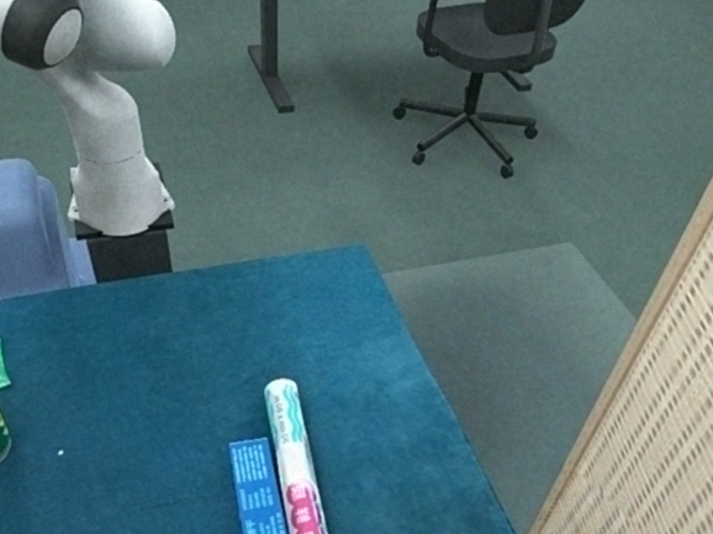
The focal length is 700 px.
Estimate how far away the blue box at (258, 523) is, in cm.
84.7
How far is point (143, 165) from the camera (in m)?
1.218
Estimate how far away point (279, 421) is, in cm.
95.9
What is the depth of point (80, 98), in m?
1.076
